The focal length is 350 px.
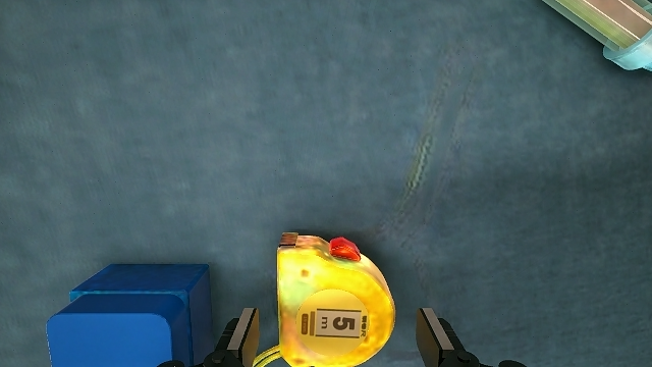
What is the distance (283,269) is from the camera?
0.613 feet

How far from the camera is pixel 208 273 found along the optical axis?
0.718ft

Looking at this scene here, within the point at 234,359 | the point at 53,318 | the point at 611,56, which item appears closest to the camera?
the point at 234,359

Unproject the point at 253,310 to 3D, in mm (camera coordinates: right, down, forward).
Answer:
(-38, 66, 184)

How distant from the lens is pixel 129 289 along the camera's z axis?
0.187 meters

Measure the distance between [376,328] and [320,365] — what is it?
0.125ft

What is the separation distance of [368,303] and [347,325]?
0.056 feet

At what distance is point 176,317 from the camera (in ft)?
0.579

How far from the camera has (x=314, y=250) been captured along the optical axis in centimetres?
19.0

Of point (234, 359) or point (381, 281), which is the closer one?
point (234, 359)

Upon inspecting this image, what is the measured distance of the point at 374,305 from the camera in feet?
0.626

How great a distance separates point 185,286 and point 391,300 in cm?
11.1

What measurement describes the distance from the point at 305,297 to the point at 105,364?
10.1 centimetres

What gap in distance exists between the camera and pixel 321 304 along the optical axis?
0.625 feet

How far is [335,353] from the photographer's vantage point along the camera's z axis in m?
0.196

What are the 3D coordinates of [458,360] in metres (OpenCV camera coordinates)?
(0.054, 0.072, 0.145)

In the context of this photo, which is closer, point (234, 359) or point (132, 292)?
point (234, 359)
